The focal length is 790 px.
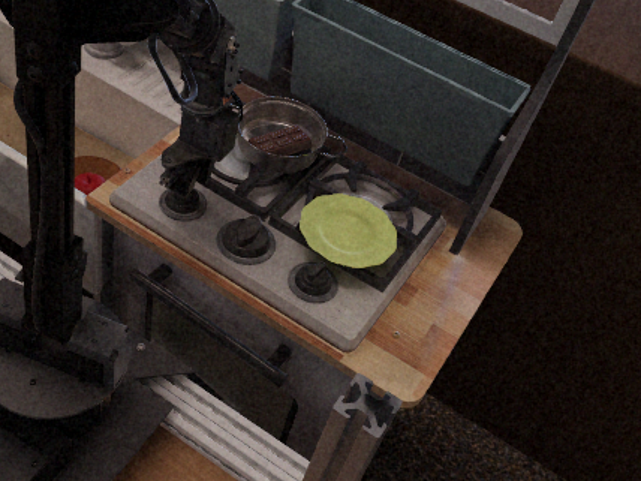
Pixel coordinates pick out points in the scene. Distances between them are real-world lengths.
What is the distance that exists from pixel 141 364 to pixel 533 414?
79.4cm

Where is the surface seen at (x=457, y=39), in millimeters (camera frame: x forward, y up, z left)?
(948, 239, -162)

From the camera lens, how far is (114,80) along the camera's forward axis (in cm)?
92.3

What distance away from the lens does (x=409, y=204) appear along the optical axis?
83.6 centimetres

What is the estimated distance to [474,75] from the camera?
0.796 meters

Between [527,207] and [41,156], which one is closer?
[41,156]

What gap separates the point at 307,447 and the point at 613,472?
61.3 centimetres

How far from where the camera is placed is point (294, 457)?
627 mm

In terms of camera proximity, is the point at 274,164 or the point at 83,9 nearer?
the point at 83,9

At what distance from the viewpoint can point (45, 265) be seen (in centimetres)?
47.8

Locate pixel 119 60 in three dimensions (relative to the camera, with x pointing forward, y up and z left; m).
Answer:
(0.950, 0.221, 0.248)

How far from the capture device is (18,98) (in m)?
0.400

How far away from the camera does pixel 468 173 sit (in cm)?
83.1

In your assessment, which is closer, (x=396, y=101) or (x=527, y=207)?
(x=396, y=101)

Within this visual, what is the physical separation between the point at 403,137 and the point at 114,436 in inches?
17.21

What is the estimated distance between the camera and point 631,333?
3.510 ft

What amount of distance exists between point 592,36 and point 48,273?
0.686 meters
